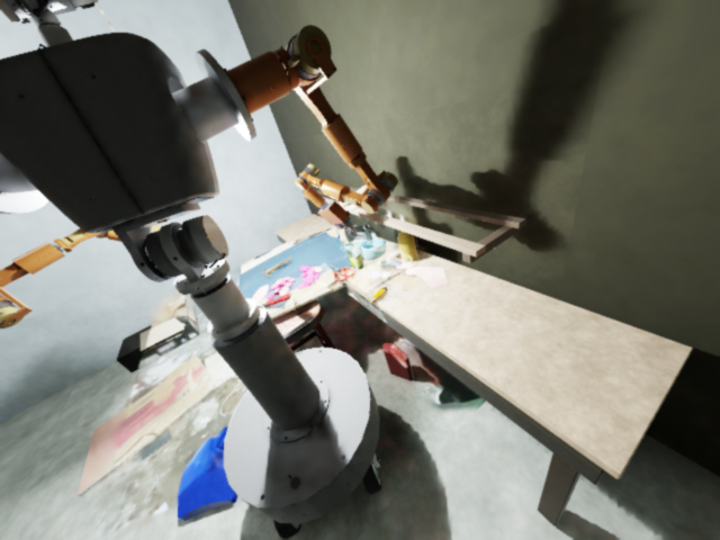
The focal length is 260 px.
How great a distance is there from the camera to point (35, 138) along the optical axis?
421 millimetres

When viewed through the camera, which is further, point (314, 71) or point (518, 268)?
point (518, 268)

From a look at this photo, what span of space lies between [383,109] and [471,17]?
0.47m

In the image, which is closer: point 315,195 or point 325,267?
point 315,195

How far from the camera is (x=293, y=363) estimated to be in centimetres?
80.2

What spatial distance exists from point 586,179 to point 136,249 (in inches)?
42.34

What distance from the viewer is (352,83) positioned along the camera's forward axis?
1198mm

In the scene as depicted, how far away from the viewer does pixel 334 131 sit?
71.5cm

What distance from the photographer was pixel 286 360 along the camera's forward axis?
0.77 m

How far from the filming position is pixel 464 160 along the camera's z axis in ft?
3.04

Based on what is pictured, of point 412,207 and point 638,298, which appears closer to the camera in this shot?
point 638,298

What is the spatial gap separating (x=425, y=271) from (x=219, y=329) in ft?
2.59

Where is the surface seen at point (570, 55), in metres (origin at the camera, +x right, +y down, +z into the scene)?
(0.477, -0.484, 0.580)

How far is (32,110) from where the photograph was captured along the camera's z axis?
410mm

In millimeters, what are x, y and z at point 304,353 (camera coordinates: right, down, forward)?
(-247, 372, 1138)

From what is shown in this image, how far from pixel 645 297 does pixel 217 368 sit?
2084mm

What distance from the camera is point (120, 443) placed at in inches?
55.56
